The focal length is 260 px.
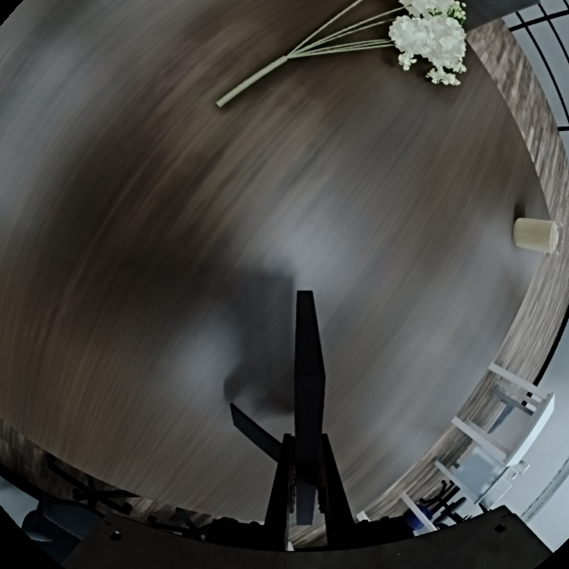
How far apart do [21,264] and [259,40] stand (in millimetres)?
284

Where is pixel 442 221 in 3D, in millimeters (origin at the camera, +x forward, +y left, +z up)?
(255, -178, 70)

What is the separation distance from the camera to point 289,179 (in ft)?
0.65

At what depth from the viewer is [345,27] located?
168mm

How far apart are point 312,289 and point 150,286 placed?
0.447ft

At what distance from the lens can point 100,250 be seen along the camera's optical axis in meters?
0.17

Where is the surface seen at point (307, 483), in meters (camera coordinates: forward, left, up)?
(0.119, -0.011, -0.112)

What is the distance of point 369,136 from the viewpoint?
207 millimetres

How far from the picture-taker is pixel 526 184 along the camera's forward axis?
0.30 m

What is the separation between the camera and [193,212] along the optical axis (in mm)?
186

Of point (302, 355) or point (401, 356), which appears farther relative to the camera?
point (401, 356)

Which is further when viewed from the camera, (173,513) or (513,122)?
(173,513)

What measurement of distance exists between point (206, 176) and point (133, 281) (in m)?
0.10

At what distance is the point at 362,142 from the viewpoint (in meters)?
0.21

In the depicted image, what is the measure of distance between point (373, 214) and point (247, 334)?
157 mm

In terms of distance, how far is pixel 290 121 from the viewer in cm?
18.6

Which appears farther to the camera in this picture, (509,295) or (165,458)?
(509,295)
